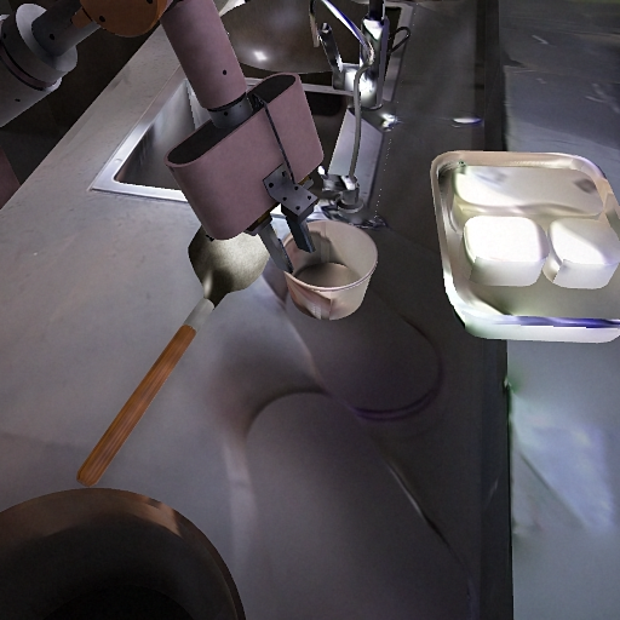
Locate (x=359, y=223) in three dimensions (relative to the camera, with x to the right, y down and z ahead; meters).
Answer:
(0.067, -0.119, 0.776)

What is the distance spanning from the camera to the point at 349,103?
975mm

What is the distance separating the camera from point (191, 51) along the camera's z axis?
43.0cm

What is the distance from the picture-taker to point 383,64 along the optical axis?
0.91m

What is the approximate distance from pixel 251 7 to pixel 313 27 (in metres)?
0.58

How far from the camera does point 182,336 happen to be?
62.7cm

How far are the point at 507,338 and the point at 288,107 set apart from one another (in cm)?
28.7

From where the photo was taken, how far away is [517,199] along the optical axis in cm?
54.9

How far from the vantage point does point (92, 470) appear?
528 millimetres

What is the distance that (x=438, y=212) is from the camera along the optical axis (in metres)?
0.57

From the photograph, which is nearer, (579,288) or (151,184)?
(579,288)

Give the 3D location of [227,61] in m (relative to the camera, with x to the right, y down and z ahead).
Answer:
(-0.065, -0.195, 0.444)

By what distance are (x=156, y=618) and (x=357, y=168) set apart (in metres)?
0.64

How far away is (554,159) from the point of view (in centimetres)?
63.0

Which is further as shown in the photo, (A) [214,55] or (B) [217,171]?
(B) [217,171]

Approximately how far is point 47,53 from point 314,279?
380mm
